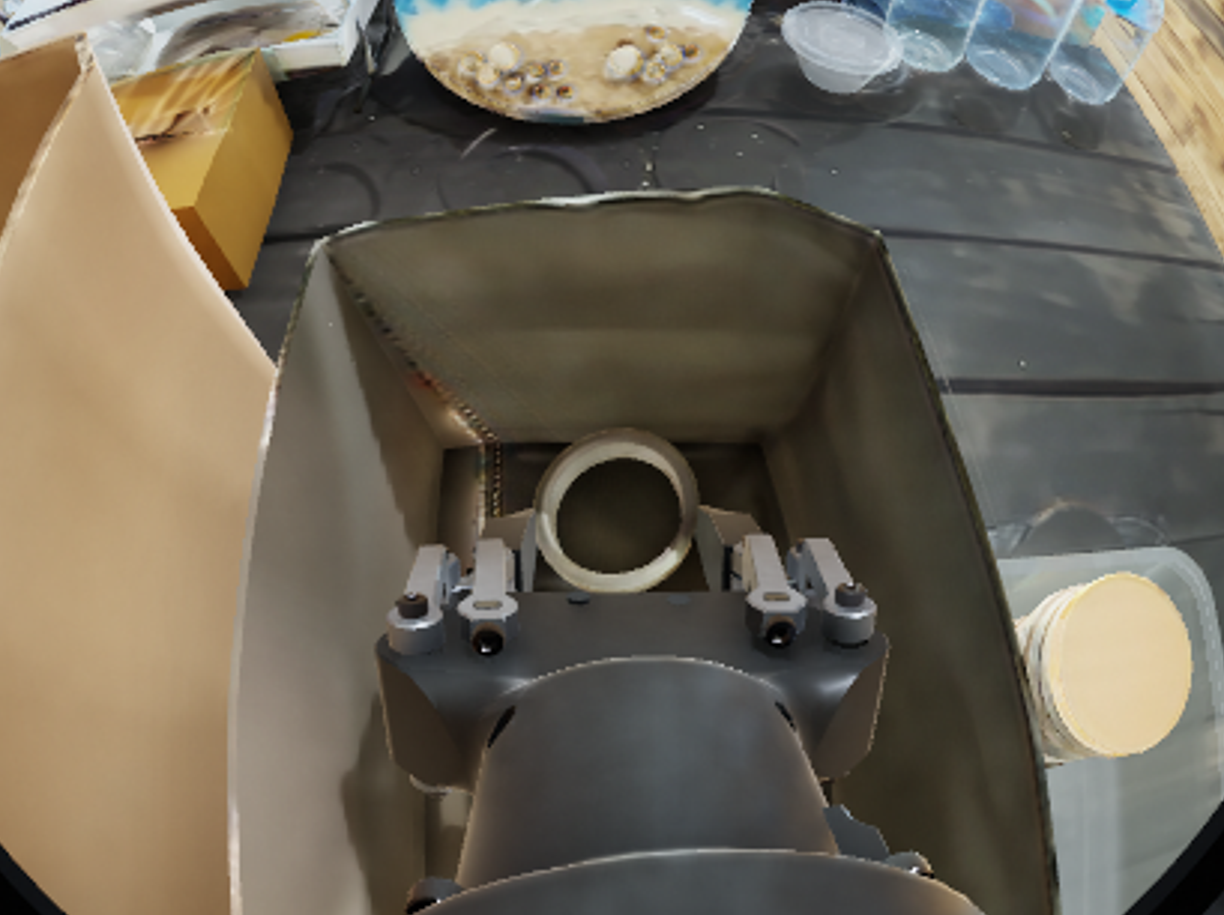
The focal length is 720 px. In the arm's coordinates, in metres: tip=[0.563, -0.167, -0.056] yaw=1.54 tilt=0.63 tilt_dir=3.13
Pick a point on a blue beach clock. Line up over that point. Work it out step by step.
Blue beach clock: pixel (567, 40)
Where the gripper would land: (615, 530)
Offset right in the image ≈ -0.020 m
Offset up in the image ≈ 0.248 m
Image right, in the arm's axes = (cos(yaw), sin(yaw)) = (cos(1.54), sin(1.54)) = (0.031, 1.000)
Image up, in the arm's axes = (-sin(yaw), cos(yaw)) = (-1.000, 0.031)
Move = offset right * image right + offset up * image up = -0.020 * (0.031, 1.000) + 0.248 * (-1.000, 0.031) = (-0.249, -0.012) m
Target = tip + move = (0.563, -0.167) + (-0.249, -0.012) = (0.314, -0.179) m
Distance to move = sqrt((-0.249)^2 + (-0.012)^2) = 0.249 m
Lined up before moving (within 0.02 m)? 0.249 >= 0.02, so no
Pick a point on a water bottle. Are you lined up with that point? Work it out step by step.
Water bottle: pixel (998, 46)
Where the gripper would land: (615, 530)
Offset right in the image ≈ 0.241 m
Offset up in the image ≈ 0.280 m
Image right, in the arm's axes = (cos(yaw), sin(yaw)) = (cos(1.54), sin(1.54)) = (0.031, 1.000)
Image up, in the arm's axes = (-sin(yaw), cos(yaw)) = (-1.000, 0.031)
Move = offset right * image right + offset up * image up = 0.241 * (0.031, 1.000) + 0.280 * (-1.000, 0.031) = (-0.273, 0.250) m
Target = tip + move = (0.563, -0.167) + (-0.273, 0.250) = (0.290, 0.083) m
Distance to move = sqrt((-0.273)^2 + 0.250^2) = 0.370 m
Lined up (within 0.02 m)? 0.370 >= 0.02, so no
